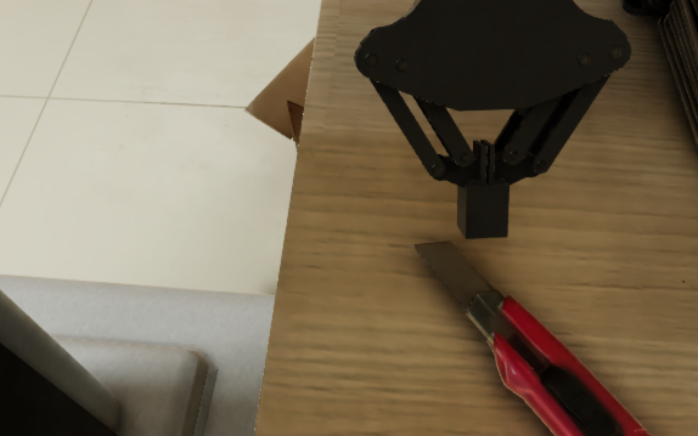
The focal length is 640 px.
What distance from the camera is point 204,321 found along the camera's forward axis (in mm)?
759

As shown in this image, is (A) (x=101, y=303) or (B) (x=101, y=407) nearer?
(B) (x=101, y=407)

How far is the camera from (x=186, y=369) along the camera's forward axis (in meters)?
0.69

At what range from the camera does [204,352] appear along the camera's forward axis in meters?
0.73

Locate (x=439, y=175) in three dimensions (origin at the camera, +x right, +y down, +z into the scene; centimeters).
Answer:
(3.2, -1.5, 22.3)

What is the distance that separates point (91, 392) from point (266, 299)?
9.61 inches

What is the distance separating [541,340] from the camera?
0.26 m

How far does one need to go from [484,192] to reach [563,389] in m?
0.09

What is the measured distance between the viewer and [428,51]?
209 millimetres

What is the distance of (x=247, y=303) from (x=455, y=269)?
52.5 centimetres

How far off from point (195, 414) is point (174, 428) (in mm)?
31

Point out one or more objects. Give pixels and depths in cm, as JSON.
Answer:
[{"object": "utility knife", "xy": [564, 378], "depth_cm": 24.8}]

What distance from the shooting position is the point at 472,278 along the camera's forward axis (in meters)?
0.28

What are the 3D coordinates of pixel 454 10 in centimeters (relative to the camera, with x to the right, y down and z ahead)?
(3.4, -6.7, 20.6)

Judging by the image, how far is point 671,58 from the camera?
351 mm

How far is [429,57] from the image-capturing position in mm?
210

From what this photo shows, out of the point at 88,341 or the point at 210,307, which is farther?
the point at 210,307

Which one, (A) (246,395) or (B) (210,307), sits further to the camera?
(B) (210,307)
